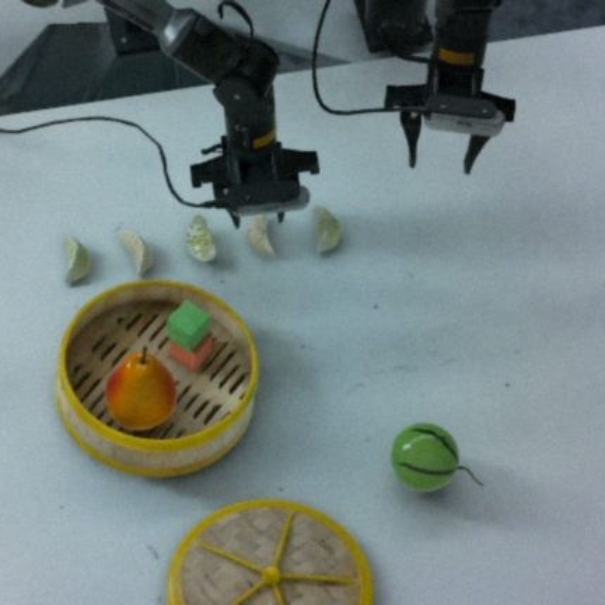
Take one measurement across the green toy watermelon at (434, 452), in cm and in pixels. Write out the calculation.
Physical size ~ 7.2 cm
Endpoints: (431, 423), (438, 488)
Size in pixels = sqrt((438 - 431)**2 + (488 - 423)**2) = 65 px
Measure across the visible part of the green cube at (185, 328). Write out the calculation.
Physical size ~ 4.7 cm
Endpoints: (176, 342), (200, 308)
Size in pixels = sqrt((200 - 176)**2 + (342 - 308)**2) = 42 px
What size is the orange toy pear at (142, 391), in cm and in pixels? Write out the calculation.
Physical size ~ 8.0 cm
Endpoints: (114, 420), (166, 368)
Size in pixels = sqrt((166 - 114)**2 + (420 - 368)**2) = 74 px
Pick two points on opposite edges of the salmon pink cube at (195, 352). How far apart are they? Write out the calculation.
Physical size ~ 4.7 cm
Endpoints: (169, 358), (211, 350)
Size in pixels = sqrt((211 - 169)**2 + (358 - 350)**2) = 43 px
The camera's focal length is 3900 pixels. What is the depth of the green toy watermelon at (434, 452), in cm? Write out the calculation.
Distance = focal length * physical size / size in pixels = 3900 * 7.2 / 65 = 432.0 cm
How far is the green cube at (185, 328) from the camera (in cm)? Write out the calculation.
Distance = focal length * physical size / size in pixels = 3900 * 4.7 / 42 = 436.4 cm
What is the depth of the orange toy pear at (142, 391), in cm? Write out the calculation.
Distance = focal length * physical size / size in pixels = 3900 * 8.0 / 74 = 421.6 cm
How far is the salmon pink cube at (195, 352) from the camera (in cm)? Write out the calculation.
Distance = focal length * physical size / size in pixels = 3900 * 4.7 / 43 = 426.3 cm
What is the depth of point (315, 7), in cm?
468.4
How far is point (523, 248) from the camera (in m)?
4.479
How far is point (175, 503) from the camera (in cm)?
425.7
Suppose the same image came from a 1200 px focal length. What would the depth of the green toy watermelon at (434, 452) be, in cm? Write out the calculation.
Distance = focal length * physical size / size in pixels = 1200 * 7.2 / 65 = 132.9 cm
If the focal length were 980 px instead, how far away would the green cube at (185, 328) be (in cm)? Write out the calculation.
Distance = focal length * physical size / size in pixels = 980 * 4.7 / 42 = 109.7 cm
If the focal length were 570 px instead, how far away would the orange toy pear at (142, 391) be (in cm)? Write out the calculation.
Distance = focal length * physical size / size in pixels = 570 * 8.0 / 74 = 61.6 cm
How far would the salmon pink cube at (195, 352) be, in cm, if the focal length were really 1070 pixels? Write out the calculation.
Distance = focal length * physical size / size in pixels = 1070 * 4.7 / 43 = 117.0 cm
